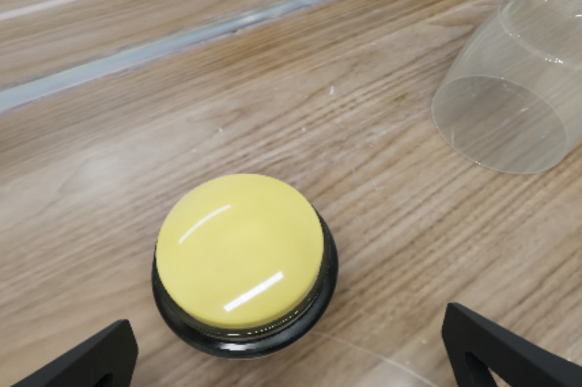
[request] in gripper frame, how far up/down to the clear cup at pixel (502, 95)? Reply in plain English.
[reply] You'd move 0.054m up.
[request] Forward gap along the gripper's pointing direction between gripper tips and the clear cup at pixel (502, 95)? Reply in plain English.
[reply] Something like 0.103m.
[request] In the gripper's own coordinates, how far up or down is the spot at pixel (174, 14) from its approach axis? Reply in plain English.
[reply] Go 0.099m up.
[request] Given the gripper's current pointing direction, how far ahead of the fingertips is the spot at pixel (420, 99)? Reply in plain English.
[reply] 0.166m ahead.
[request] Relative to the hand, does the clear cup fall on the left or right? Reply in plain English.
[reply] Confirmed: right.
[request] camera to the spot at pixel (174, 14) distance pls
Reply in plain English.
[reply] About 0.276m from the camera.
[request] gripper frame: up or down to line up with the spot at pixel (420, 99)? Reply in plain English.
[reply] Move the gripper up.
